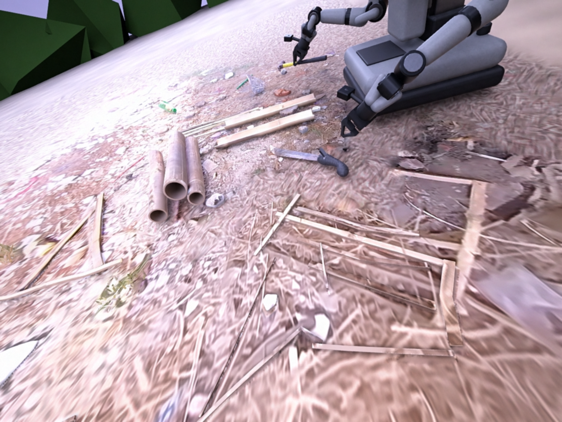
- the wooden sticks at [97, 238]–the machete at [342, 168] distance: 101.9 cm
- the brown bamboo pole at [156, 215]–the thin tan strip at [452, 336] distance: 98.5 cm
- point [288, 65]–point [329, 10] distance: 33.5 cm
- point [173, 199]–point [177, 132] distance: 53.1 cm
